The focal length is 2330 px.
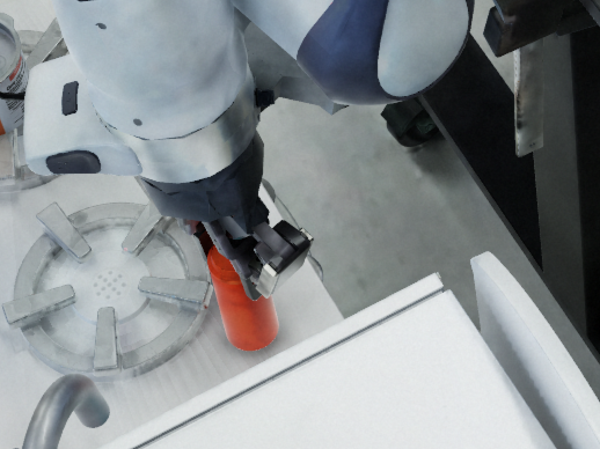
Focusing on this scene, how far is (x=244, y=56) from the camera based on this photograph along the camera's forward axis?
1258 mm

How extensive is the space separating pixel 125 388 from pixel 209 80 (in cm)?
34.9

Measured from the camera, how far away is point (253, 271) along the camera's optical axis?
140.8 cm

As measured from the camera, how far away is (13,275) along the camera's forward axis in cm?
157.4

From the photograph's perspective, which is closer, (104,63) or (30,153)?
(104,63)

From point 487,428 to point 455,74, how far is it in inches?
40.48

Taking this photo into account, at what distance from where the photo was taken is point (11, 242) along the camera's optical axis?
1.588 m

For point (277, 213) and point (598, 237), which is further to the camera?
point (598, 237)

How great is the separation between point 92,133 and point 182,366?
288 mm

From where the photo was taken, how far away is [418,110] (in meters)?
2.070

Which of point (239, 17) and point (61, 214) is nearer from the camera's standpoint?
point (239, 17)

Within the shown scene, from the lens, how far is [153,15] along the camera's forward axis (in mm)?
1160

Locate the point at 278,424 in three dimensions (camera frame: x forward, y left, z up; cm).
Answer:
(106.1, 1.0, -9.1)

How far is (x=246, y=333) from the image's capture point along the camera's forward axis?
149.4 cm

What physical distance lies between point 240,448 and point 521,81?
39.9 cm

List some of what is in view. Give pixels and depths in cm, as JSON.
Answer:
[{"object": "faucet", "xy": [64, 396], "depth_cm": 133.6}, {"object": "red squeeze bottle", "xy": [256, 325], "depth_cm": 148.9}]

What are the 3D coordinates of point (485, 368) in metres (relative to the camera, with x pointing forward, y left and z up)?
(1.062, -0.085, -0.066)

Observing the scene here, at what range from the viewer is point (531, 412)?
41.22 inches
